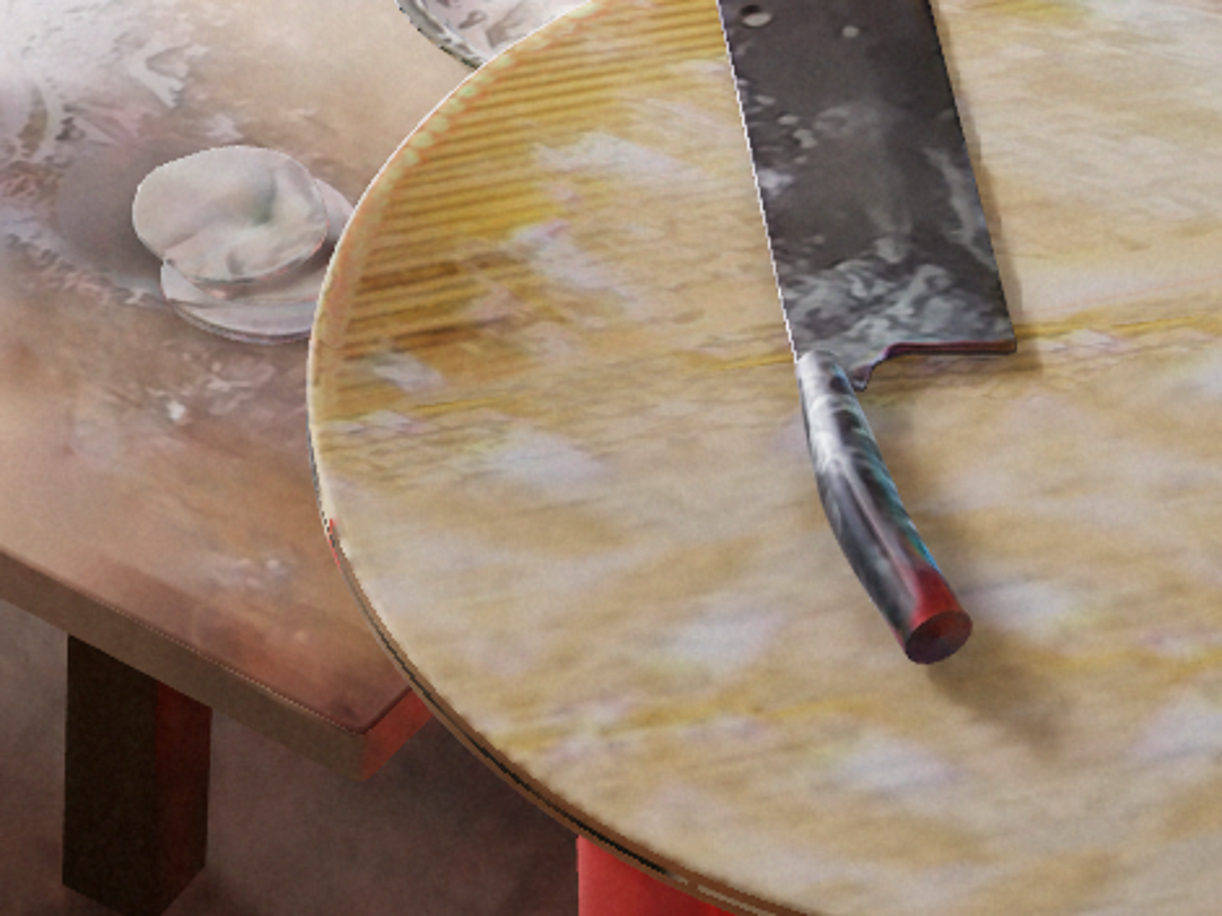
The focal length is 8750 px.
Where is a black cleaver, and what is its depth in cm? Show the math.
Position in the image: (836, 182)
Opposite edges: (788, 333), (1003, 289)
Apparent span = √((1003 − 788)² + (333 − 289)²) = 219 px
Real span ≈ 7.1 cm
Depth = focal length × real span / apparent span = 8750 × 7.1 / 219 = 283.7 cm
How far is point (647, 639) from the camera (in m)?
2.585
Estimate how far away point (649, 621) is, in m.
2.591
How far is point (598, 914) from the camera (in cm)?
279.1
